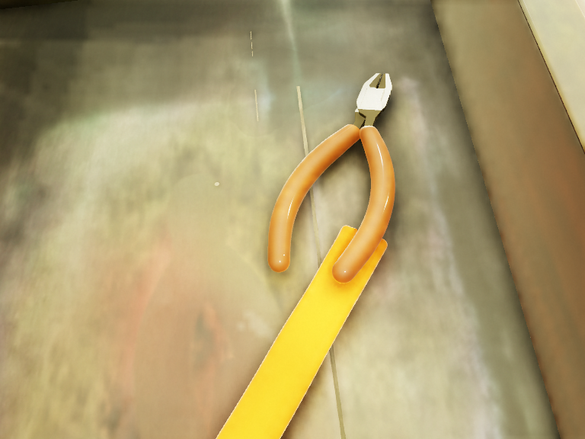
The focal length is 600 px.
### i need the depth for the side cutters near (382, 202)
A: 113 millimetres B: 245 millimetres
B: 245 millimetres

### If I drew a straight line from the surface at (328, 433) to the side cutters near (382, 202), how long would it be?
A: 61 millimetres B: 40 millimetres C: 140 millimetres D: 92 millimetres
D: 92 millimetres

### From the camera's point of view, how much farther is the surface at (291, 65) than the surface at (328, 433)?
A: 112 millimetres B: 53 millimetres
A: 112 millimetres

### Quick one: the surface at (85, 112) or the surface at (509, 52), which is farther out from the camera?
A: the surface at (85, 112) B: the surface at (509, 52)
A: the surface at (85, 112)

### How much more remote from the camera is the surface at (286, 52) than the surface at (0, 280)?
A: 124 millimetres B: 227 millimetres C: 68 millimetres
C: 68 millimetres

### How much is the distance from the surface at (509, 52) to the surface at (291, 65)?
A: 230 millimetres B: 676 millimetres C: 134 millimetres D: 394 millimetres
C: 134 millimetres

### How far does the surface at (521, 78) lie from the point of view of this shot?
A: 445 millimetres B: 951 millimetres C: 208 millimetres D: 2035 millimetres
C: 208 millimetres

